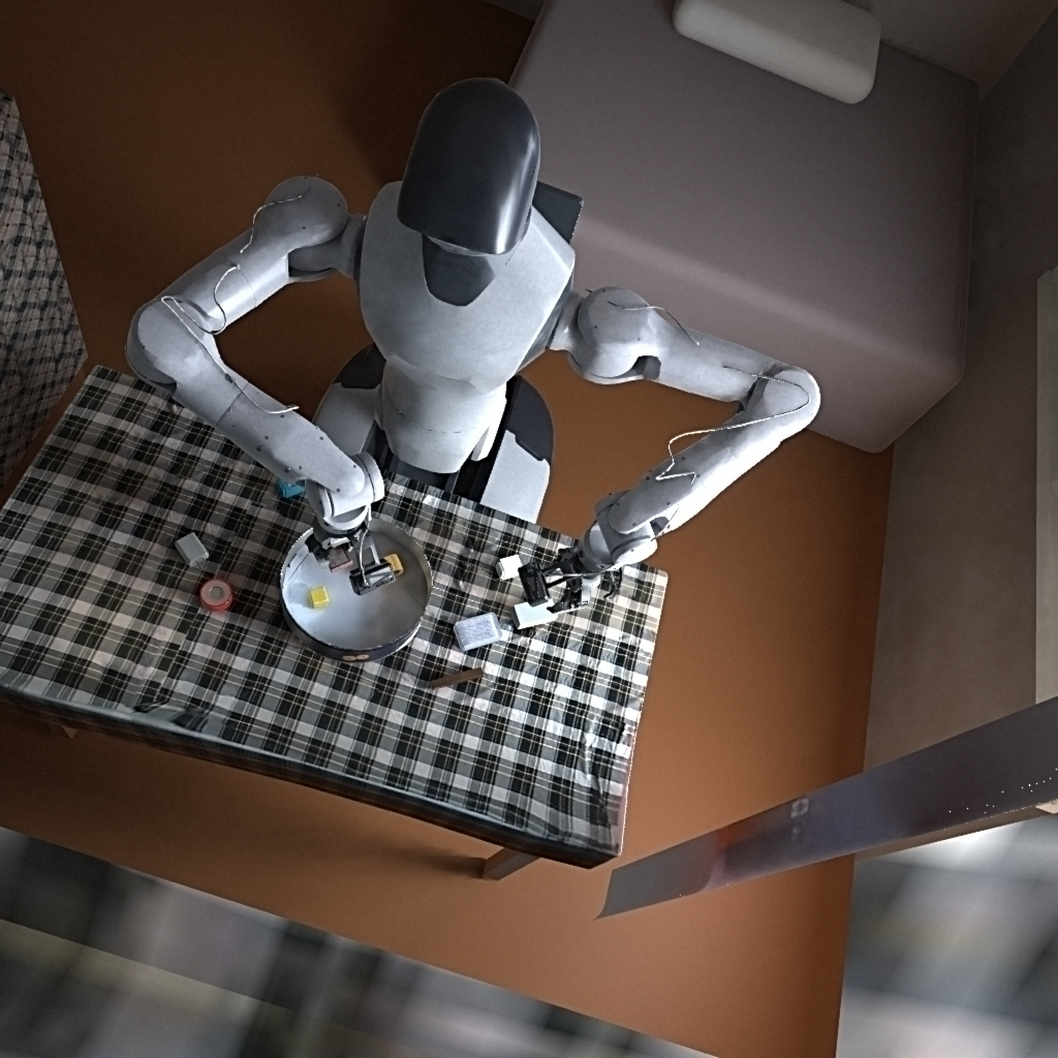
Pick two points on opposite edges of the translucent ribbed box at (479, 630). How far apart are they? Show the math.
True span ≈ 8.2 cm
Edges: (456, 637), (499, 625)
Span in pixels = √((499 − 456)² + (637 − 625)²) = 45 px
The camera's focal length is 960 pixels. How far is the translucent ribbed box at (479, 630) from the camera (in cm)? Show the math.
Distance from the camera = focal length × true span / span in pixels = 960 × 8.2 / 45 = 174.9 cm
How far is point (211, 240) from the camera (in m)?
2.915
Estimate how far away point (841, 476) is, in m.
3.097
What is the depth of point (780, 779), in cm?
258.6
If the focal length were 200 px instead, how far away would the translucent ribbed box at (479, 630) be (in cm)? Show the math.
Distance from the camera = focal length × true span / span in pixels = 200 × 8.2 / 45 = 36.4 cm
